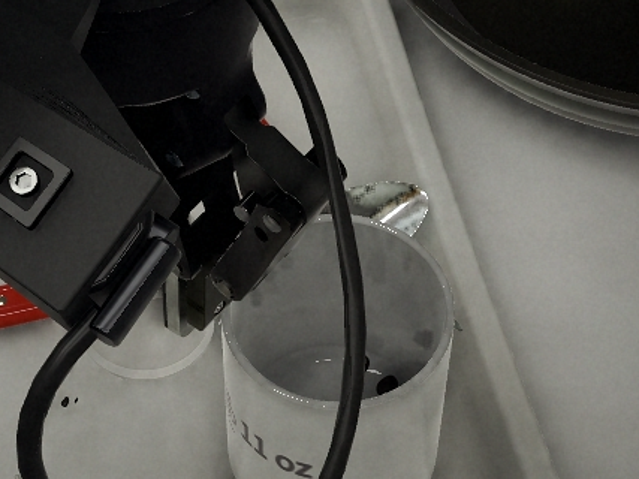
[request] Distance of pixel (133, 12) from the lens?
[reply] 46cm.
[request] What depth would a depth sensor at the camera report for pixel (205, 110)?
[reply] 50cm.
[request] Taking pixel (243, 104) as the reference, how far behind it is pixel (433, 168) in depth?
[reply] 31cm.
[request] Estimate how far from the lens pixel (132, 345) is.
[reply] 61cm.
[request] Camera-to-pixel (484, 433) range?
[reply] 77cm.
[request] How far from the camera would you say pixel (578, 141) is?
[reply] 87cm.
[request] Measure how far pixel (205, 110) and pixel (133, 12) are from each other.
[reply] 5cm.
